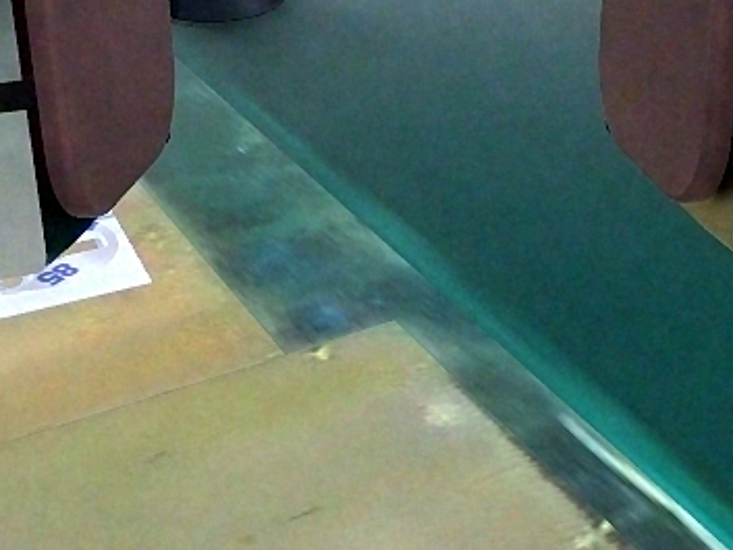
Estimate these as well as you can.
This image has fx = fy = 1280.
Guess how far pixel (75,478) is from the lens. Reply in plain English. Relative to the camera, pixel (75,478) sits at a depth of 27.9 cm.
Tell me the distance from the camera to pixel (520,115). Reply in plain English. From the viewpoint of this photo, pixel (520,115) is 46.8 cm away.
camera to pixel (376,204) distance pls
Reply in plain English. Along the camera's viewing axis, pixel (376,204) is 41.1 cm out.
Estimate the distance from the camera to pixel (38,517). Reply in plain English. In this image, the depth of pixel (38,517) is roughly 26.8 cm.
What is the distance between the camera and pixel (497,115)? Reply in plain English. The scene depth at pixel (497,115) is 46.8 cm.
How far from the camera would you say pixel (715,351) is? Reply in plain English. The camera sees pixel (715,351) at a depth of 33.3 cm.
What's the camera depth reading for pixel (250,241)? Reply in plain English. Pixel (250,241) appears at a camera distance of 37.0 cm.
What is the distance between pixel (250,241) and pixel (520,115), measured point to point? Reply in plain English. Measured in 3D, the distance from pixel (250,241) to pixel (520,115) is 14.1 cm.
